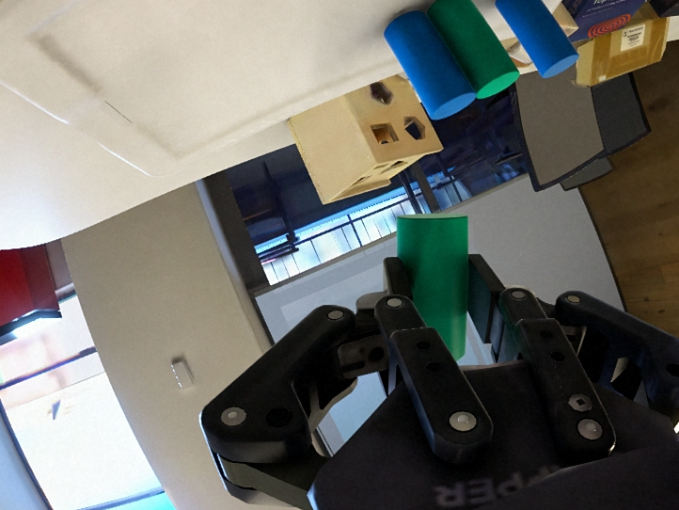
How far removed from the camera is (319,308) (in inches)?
4.87

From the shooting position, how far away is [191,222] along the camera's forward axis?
1.660 m

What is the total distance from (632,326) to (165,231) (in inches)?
68.98

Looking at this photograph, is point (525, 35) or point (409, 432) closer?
point (409, 432)

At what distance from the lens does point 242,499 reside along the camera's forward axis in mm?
86

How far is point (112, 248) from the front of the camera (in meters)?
1.599

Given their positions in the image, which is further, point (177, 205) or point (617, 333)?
point (177, 205)

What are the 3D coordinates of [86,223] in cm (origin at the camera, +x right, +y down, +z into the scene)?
(-42.1, -4.7, 59.5)

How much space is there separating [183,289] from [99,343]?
1.544 ft

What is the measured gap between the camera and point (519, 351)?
3.91 inches

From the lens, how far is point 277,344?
10.6 cm

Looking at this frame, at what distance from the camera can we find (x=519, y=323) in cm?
10.2

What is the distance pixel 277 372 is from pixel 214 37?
0.149m

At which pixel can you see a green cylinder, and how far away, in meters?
[458,31], 0.194 meters

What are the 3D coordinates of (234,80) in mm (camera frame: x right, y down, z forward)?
(-58, -94, 205)

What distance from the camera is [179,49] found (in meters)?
0.158

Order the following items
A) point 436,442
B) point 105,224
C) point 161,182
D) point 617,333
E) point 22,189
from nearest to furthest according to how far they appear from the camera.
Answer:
point 436,442 < point 617,333 < point 22,189 < point 161,182 < point 105,224

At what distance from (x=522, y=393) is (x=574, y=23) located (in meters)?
0.612

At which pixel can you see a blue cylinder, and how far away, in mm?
(532,32), 204 mm
